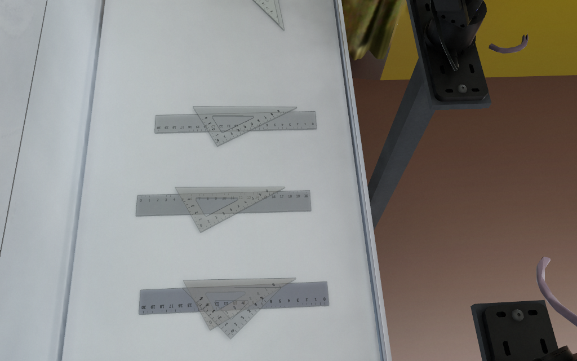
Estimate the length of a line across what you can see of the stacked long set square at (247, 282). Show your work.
True size ≈ 11.7 cm
Edge pixels: (185, 284), (290, 282)
Apparent size = √((290 − 185)² + (284 − 282)²) = 105 px
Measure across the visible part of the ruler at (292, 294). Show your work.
True size ≈ 6.1 cm
Edge pixels: (273, 296), (328, 293)
Apparent size = √((328 − 273)² + (296 − 293)²) = 55 px
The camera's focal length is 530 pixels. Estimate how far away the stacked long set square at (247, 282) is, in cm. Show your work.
Depth = focal length × true size ÷ apparent size = 530 × 11.7 ÷ 105 = 59.1 cm
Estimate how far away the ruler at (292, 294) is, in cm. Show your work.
Depth = focal length × true size ÷ apparent size = 530 × 6.1 ÷ 55 = 58.8 cm
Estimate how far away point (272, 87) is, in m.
0.73
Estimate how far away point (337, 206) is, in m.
0.65
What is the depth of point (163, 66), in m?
0.73
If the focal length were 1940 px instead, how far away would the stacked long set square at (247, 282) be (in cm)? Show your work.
Depth = focal length × true size ÷ apparent size = 1940 × 11.7 ÷ 105 = 216.2 cm
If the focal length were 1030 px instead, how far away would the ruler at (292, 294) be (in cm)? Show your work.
Depth = focal length × true size ÷ apparent size = 1030 × 6.1 ÷ 55 = 114.2 cm
